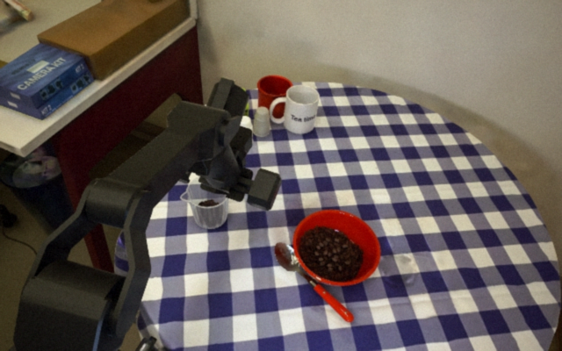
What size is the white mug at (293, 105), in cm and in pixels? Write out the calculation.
Physical size ≈ 11.7 cm
Opposite edges: (289, 130), (297, 85)
Apparent size = sqrt((297 - 289)^2 + (130 - 85)^2) = 46 px
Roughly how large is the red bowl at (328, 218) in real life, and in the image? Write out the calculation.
Physical size ≈ 16.2 cm
Opposite edges: (293, 247), (380, 247)
Apparent size = 380 - 293 = 87 px
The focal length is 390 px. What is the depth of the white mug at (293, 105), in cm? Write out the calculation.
Depth = focal length * physical size / apparent size = 390 * 11.7 / 46 = 99.2 cm
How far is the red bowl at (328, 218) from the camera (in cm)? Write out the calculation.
Depth = focal length * physical size / apparent size = 390 * 16.2 / 87 = 72.6 cm
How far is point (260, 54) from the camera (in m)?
1.410
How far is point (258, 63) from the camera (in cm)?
143.9
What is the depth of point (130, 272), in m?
0.308
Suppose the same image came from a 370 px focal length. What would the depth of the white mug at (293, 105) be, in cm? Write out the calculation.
Depth = focal length * physical size / apparent size = 370 * 11.7 / 46 = 94.1 cm
